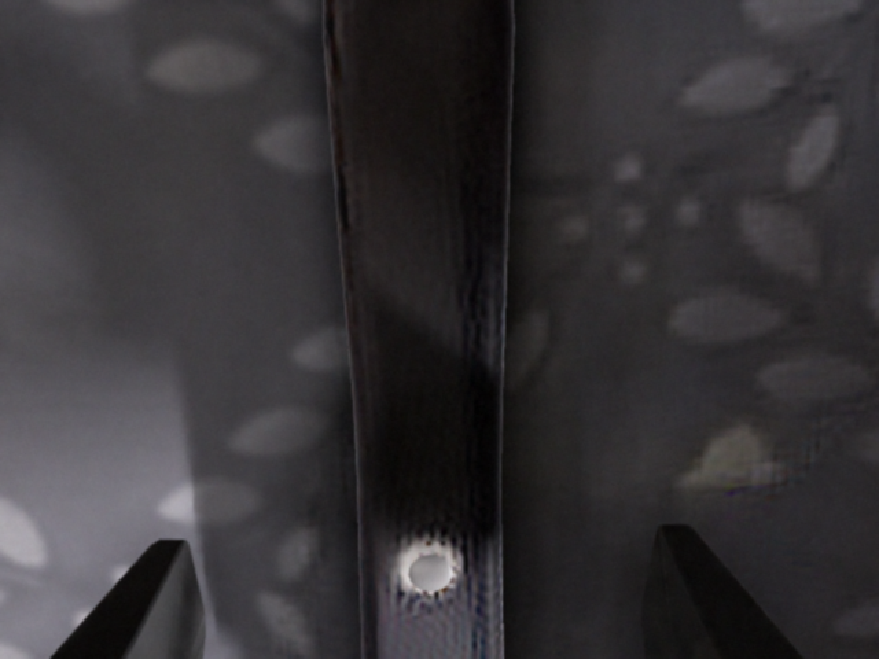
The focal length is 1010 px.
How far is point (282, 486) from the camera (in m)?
0.118
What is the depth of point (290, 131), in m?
0.104
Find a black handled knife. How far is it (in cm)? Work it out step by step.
Pixel: (414, 378)
Opposite edges: (347, 329), (505, 329)
Size in the image = 505 - 347 = 158 px
Actual size ≈ 1.5 cm
Depth = focal length * actual size / size in the image = 1010 * 1.5 / 158 = 9.6 cm
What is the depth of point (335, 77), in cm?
9.0
